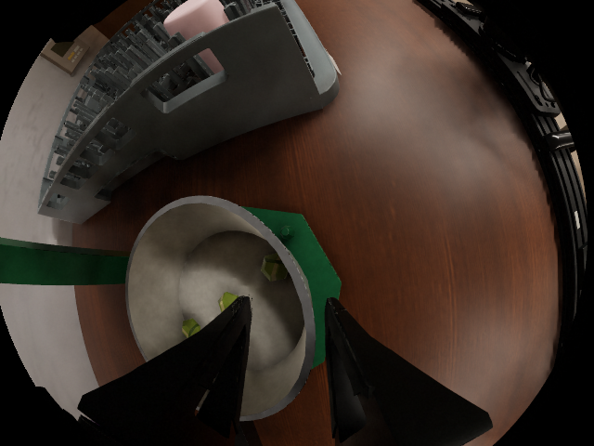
**Question:** For this image, is the gray dishwasher rack at (251, 45) less than 0.042 meters away from the camera? True or false?
**Answer:** False

**Question:** Tell me the distance from the viewpoint to the spot at pixel (242, 58). In meters, please.
**Answer:** Approximately 0.103 meters

**Question:** What depth does the camera see the spot at pixel (120, 298) at? In meters, please.
**Answer:** Approximately 0.197 meters

**Question:** What is the direct line distance between the gray dishwasher rack at (251, 45) and the spot at pixel (120, 298)? In meters, please.
**Answer:** Approximately 0.306 meters

**Question:** At what distance from the camera does the spot at pixel (229, 337) appear? In meters, please.
**Answer:** Approximately 0.061 meters

**Question:** Which one is less deep in the scene, the spot at pixel (252, 109) or the spot at pixel (178, 78)?
**Answer:** The spot at pixel (252, 109)

**Question:** Less than 0.073 meters from the camera: is that where the spot at pixel (483, 121) is? True or false?
**Answer:** False

